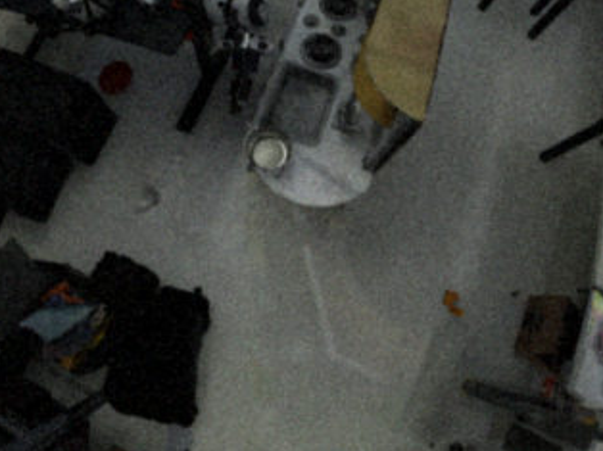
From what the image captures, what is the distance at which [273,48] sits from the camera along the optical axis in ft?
3.380

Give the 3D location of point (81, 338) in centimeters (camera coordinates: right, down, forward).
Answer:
(-68.2, 36.8, 114.1)

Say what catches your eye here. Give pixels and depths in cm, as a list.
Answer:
- silver pot (269, 154): 116.7 cm
- black bag (118, 277): 126.0 cm

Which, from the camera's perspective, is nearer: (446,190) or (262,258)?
(262,258)

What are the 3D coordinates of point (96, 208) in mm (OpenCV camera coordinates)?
(-889, -67, 1651)

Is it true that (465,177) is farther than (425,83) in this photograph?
Yes

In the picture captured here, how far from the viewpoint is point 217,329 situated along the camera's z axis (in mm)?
1632

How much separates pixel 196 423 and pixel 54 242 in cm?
100.1

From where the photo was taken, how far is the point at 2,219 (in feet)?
5.158

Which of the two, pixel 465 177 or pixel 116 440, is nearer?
pixel 116 440

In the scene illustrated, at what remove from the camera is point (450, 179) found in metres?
1.816

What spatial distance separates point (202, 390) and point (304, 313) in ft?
1.746

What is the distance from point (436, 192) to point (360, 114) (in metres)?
0.755

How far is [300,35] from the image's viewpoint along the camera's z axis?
123.5 centimetres

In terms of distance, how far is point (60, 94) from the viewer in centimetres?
131.6

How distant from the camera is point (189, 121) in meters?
1.706

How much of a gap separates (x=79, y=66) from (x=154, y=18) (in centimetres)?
96.7

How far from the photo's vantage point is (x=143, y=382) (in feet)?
3.974
